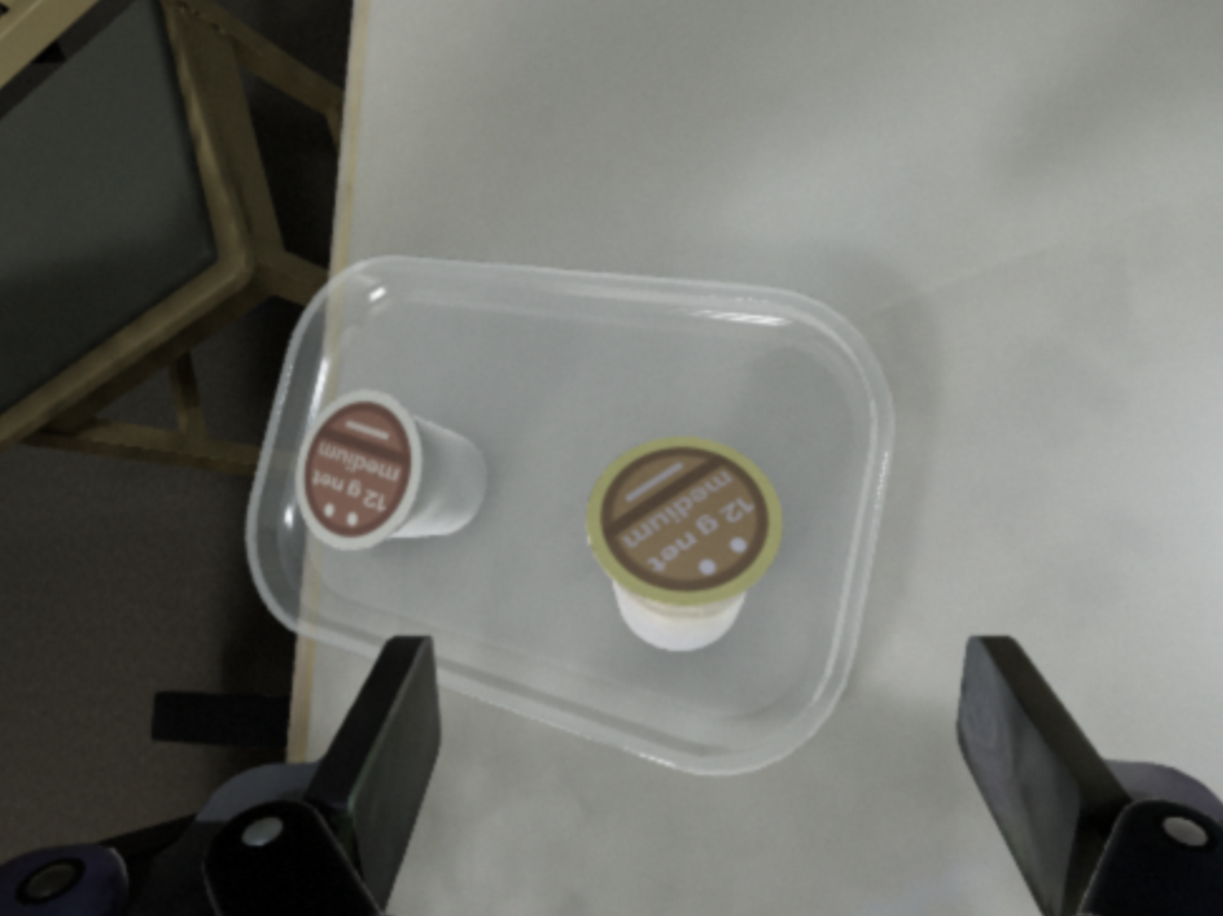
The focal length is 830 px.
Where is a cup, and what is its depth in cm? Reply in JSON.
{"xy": [684, 541], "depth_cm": 20.5}
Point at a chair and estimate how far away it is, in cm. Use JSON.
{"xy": [69, 301], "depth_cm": 88.3}
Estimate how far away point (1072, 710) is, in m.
0.213
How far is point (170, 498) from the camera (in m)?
1.451
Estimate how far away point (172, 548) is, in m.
1.429
